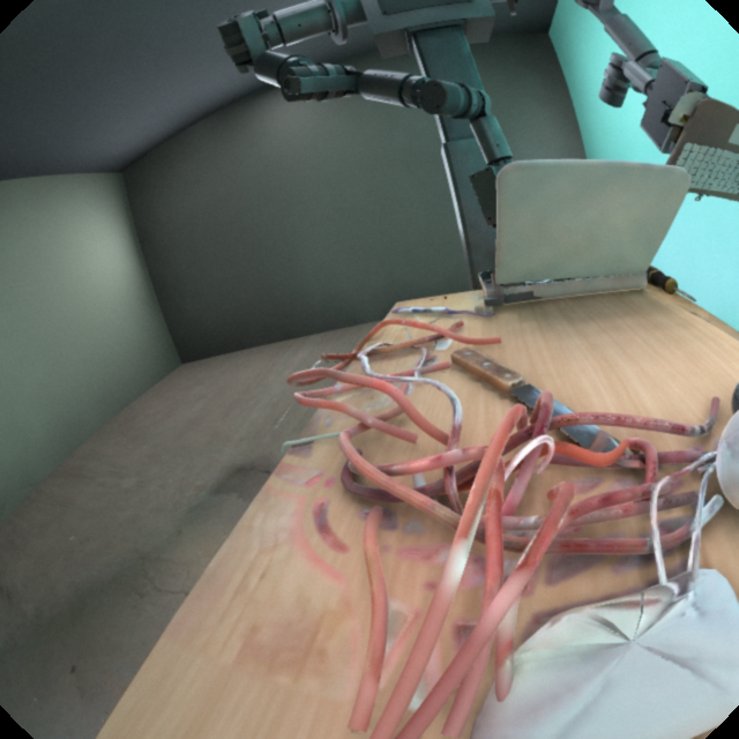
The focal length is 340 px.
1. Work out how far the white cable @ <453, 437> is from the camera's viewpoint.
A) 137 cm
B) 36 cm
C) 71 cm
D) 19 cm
D
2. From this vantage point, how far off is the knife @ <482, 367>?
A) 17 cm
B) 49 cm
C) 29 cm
C
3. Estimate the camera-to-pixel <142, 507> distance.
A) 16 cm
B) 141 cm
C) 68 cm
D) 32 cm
B
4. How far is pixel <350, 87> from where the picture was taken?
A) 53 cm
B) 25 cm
A
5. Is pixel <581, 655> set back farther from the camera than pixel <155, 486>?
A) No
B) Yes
A
